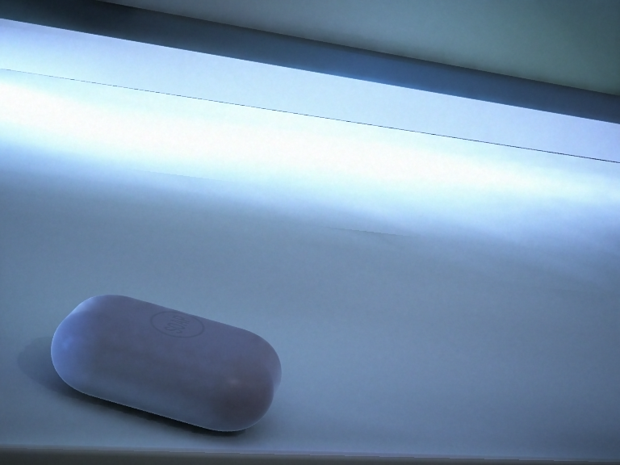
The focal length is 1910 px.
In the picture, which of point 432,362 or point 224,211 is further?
point 224,211

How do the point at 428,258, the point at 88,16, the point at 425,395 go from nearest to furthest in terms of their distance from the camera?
the point at 425,395 < the point at 428,258 < the point at 88,16

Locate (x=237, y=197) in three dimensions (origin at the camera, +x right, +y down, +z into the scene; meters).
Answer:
(-0.031, -0.015, 0.812)

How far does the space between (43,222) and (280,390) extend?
0.511 feet

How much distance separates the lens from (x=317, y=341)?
24.66 inches

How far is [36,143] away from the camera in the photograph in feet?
2.662

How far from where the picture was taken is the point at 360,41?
96.0cm

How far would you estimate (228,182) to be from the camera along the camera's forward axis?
837mm

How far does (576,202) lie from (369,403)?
474 millimetres

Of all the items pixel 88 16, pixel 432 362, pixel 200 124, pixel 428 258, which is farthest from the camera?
pixel 200 124

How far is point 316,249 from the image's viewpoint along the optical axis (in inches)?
29.74

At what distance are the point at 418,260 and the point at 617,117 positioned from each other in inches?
12.60

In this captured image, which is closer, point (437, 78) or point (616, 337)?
point (616, 337)

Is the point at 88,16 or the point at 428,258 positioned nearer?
the point at 428,258

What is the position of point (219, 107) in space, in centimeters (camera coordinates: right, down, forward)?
(-4.8, -6.7, 102.1)

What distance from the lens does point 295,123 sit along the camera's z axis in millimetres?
1035

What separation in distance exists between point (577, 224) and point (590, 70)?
124 mm

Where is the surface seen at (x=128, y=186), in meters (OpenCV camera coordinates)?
(-0.074, -0.019, 0.778)

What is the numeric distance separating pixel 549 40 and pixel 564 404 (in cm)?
42.9

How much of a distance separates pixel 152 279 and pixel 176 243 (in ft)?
0.195

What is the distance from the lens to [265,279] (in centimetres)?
68.8

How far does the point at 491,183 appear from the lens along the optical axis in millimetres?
1014

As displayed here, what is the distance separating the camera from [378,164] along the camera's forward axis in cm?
98.1
